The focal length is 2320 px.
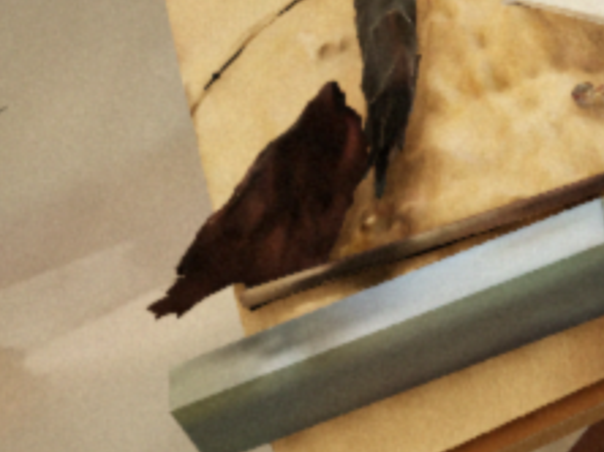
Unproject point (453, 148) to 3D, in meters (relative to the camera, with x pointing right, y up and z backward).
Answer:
(0.147, 0.075, -2.258)

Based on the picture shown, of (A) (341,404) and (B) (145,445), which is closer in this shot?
(A) (341,404)

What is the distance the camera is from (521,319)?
2058 mm

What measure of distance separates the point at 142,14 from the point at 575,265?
1989 millimetres

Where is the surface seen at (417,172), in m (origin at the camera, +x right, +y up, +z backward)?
(0.113, 0.052, -2.277)

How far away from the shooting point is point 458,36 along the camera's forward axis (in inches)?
92.53

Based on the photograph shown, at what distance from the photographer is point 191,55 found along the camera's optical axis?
254.3 cm

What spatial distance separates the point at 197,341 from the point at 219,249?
3.517 ft

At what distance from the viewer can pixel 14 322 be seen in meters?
3.56

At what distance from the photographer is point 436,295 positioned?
205.6 centimetres

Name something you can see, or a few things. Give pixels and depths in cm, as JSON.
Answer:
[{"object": "long box", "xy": [436, 298], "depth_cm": 205.3}, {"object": "long dark rod", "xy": [409, 246], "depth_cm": 219.0}, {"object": "dark jagged cloth", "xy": [292, 175], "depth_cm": 227.9}, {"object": "dark elongated bag", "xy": [393, 23], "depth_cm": 231.1}]

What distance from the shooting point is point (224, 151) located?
2.42 meters

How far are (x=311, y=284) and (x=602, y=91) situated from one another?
0.33 metres

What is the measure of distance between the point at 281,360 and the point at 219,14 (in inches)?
23.61

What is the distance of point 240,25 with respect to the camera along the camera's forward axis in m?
2.54

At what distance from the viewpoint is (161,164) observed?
3643 mm

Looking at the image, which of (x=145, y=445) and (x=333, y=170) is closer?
(x=333, y=170)
